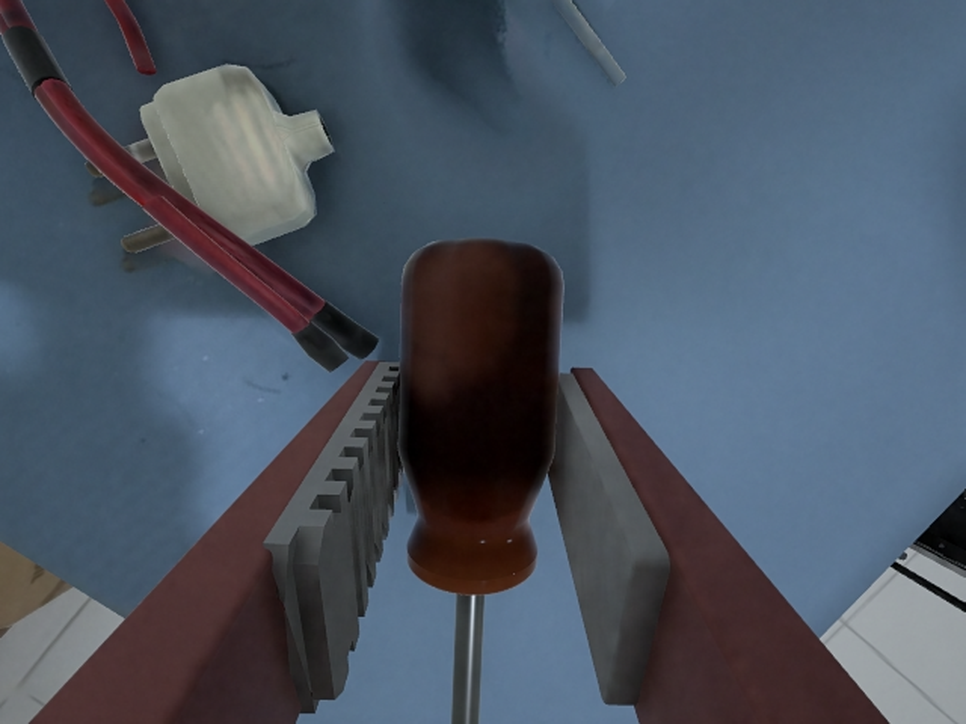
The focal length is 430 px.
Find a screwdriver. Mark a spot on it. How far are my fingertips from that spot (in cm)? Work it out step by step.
Where the fingertips would meet: pixel (477, 417), depth ≈ 7.5 cm
Screwdriver: pixel (471, 287), depth ≈ 5.7 cm
Forward = object depth - fingertip depth = 5.7 - 7.5 = -1.8 cm
Right of the fingertips ≈ -0.1 cm
Down from the fingertips ≈ -2.0 cm
Straight-line distance = √(forward² + right² + down²) = √((-1.8)² + (-0.1)² + (-2.0)²) = 2.7 cm
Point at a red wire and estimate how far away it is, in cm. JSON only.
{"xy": [130, 21], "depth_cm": 10.5}
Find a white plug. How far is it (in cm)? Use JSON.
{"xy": [219, 171], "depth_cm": 9.7}
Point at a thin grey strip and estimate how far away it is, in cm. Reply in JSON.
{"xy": [577, 17], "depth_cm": 10.8}
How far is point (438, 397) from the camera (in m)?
0.061
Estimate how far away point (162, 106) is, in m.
0.095
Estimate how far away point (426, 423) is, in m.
0.062
